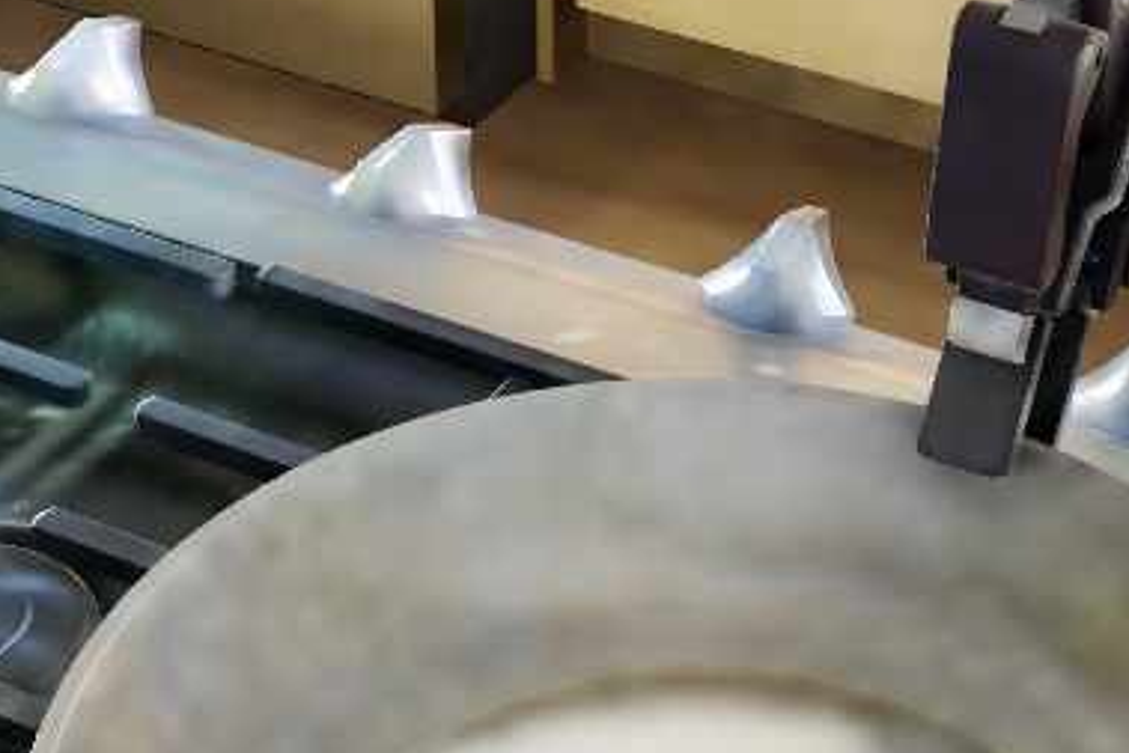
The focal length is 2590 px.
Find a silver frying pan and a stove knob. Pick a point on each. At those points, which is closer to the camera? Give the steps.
Silver frying pan: pixel (737, 736), depth ≈ 59.0 cm
Stove knob: pixel (117, 93), depth ≈ 83.3 cm
Depths: 59.0 < 83.3
Closer to the camera: silver frying pan
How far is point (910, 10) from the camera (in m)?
2.445
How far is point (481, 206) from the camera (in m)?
2.500
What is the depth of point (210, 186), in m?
0.791
